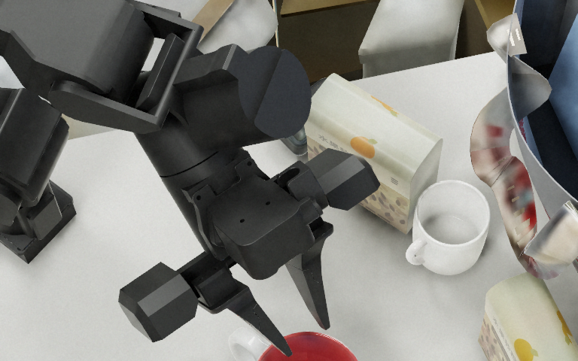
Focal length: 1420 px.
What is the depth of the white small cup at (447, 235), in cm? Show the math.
Physical size ≈ 7.9 cm
Endpoints: (440, 274), (459, 180)
Apparent size = √((459 − 440)² + (274 − 180)²) = 96 px
Depth = focal length × physical size ÷ apparent size = 1420 × 7.9 ÷ 96 = 116.9 cm
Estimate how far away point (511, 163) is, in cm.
106.7
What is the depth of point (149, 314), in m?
0.909
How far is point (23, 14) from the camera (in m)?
0.867
